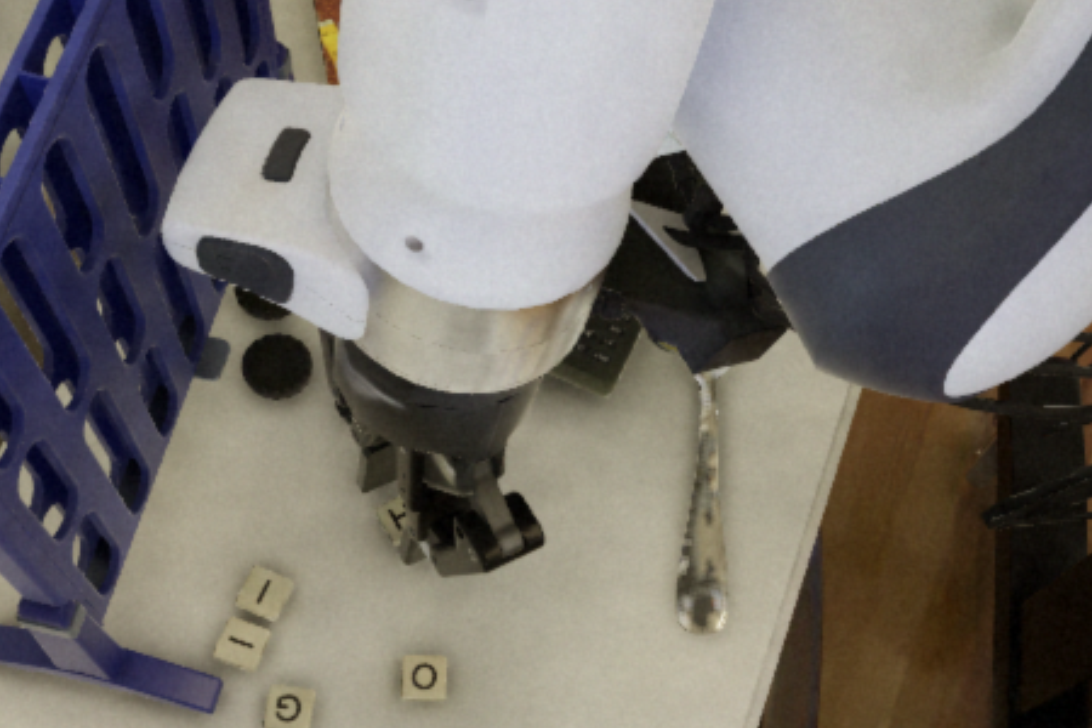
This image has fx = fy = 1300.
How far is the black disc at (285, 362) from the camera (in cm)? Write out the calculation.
Real span ≈ 3.2 cm
Opposite edges: (245, 382), (308, 351)
Span in pixels = √((308 − 245)² + (382 − 351)²) = 70 px
Distance = focal length × real span ÷ span in pixels = 1300 × 3.2 ÷ 70 = 59.4 cm
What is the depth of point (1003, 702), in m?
1.10
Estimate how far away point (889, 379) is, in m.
0.33
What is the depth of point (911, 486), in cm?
130.9
